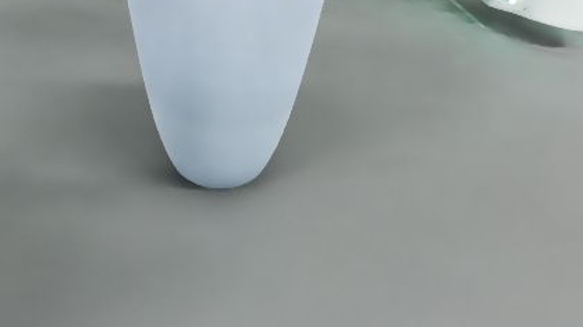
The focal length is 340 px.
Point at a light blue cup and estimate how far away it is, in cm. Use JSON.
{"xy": [223, 24], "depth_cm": 11.1}
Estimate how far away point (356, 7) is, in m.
0.47
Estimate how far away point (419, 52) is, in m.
0.38
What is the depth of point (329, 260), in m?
0.16
